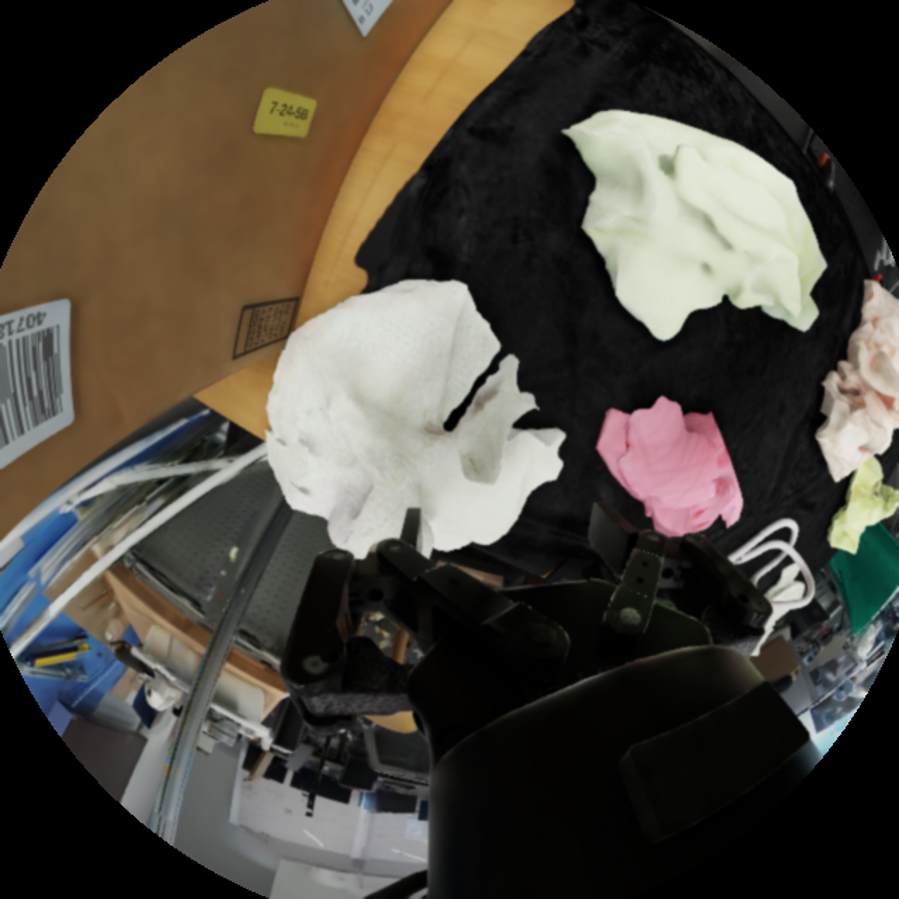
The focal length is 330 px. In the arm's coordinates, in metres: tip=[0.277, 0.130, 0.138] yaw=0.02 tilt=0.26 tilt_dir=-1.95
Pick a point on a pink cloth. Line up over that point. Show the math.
Pink cloth: at (667, 483)
Spot straight below the gripper: (497, 420)
Gap right in the image ≈ 0.172 m
Gap up in the image ≈ -0.049 m
Image right, in the arm's axes = (cos(yaw), sin(yaw)) = (cos(0.02), sin(0.02)) = (1.000, 0.020)
Image up, in the arm's axes = (-sin(yaw), cos(yaw)) = (-0.020, 1.000)
Move = gap right × image right + gap up × image up = 0.172 × (1.000, 0.020) + (-0.049) × (-0.020, 1.000) = (0.173, -0.046) m
Goal = tip + move = (0.277, 0.130) + (0.173, -0.046) = (0.450, 0.084) m
Distance to move = √(0.173² + (-0.046)²) = 0.179 m
Already lined up (within 0.02 m)? 0.179 ≥ 0.02, so no
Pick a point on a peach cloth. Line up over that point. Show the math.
Peach cloth: at (825, 438)
Spot straight below the gripper: (497, 420)
Gap right in the image ≈ 0.403 m
Gap up in the image ≈ 0.020 m, ignoring height (the point only appears below the landing spot because of the viewpoint)
Image right, in the arm's axes = (cos(yaw), sin(yaw)) = (cos(0.02), sin(0.02)) = (1.000, 0.020)
Image up, in the arm's axes = (-sin(yaw), cos(yaw)) = (-0.020, 1.000)
Move = gap right × image right + gap up × image up = 0.403 × (1.000, 0.020) + 0.020 × (-0.020, 1.000) = (0.403, 0.028) m
Goal = tip + move = (0.277, 0.130) + (0.403, 0.028) = (0.680, 0.158) m
Distance to move = √(0.403² + 0.028²) = 0.404 m
Already lined up (within 0.02 m)? 0.404 ≥ 0.02, so no
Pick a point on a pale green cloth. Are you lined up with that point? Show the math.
Pale green cloth: at (651, 221)
Spot straight below the gripper: (497, 420)
Gap right in the image ≈ 0.095 m
Gap up in the image ≈ 0.167 m
Image right, in the arm's axes = (cos(yaw), sin(yaw)) = (cos(0.02), sin(0.02)) = (1.000, 0.020)
Image up, in the arm's axes = (-sin(yaw), cos(yaw)) = (-0.020, 1.000)
Move = gap right × image right + gap up × image up = 0.095 × (1.000, 0.020) + 0.167 × (-0.020, 1.000) = (0.092, 0.169) m
Goal = tip + move = (0.277, 0.130) + (0.092, 0.169) = (0.369, 0.299) m
Distance to move = √(0.092² + 0.169²) = 0.192 m
Lined up (within 0.02 m)? 0.192 ≥ 0.02, so no
